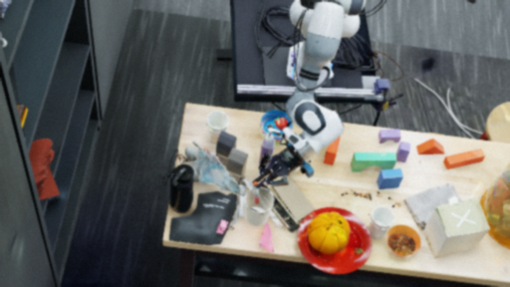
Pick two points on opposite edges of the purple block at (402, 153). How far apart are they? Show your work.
Actual span ≈ 7.7 cm
Edge pixels: (400, 161), (406, 142)
Span in the image = √((406 - 400)² + (161 - 142)²) = 20 px
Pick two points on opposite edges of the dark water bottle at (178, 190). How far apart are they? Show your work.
Actual span ≈ 7.5 cm
Edge pixels: (170, 190), (193, 191)
Span in the image = √((193 - 170)² + (191 - 190)²) = 23 px
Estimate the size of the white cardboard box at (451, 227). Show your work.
Actual span ≈ 22.5 cm
Edge pixels: (425, 238), (484, 214)
Span in the image = √((484 - 425)² + (238 - 214)²) = 64 px
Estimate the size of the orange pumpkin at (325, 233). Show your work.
Actual span ≈ 14.2 cm
Edge pixels: (306, 233), (349, 233)
Span in the image = 349 - 306 = 43 px
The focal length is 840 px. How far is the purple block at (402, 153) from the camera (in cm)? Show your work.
Distance from the camera = focal length × actual span / span in the image = 840 × 7.7 / 20 = 323.4 cm
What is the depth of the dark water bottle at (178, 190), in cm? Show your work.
Distance from the camera = focal length × actual span / span in the image = 840 × 7.5 / 23 = 273.9 cm
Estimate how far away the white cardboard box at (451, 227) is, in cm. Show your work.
Distance from the camera = focal length × actual span / span in the image = 840 × 22.5 / 64 = 295.3 cm
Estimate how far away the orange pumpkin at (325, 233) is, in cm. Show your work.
Distance from the camera = focal length × actual span / span in the image = 840 × 14.2 / 43 = 277.4 cm
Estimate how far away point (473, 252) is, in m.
2.90
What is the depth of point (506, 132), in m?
3.63
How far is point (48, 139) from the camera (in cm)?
324.7
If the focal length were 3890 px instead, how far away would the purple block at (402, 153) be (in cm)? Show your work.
Distance from the camera = focal length × actual span / span in the image = 3890 × 7.7 / 20 = 1497.7 cm
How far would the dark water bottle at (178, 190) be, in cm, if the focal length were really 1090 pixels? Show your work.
Distance from the camera = focal length × actual span / span in the image = 1090 × 7.5 / 23 = 355.4 cm
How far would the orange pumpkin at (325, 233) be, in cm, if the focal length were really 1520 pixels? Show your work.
Distance from the camera = focal length × actual span / span in the image = 1520 × 14.2 / 43 = 502.0 cm
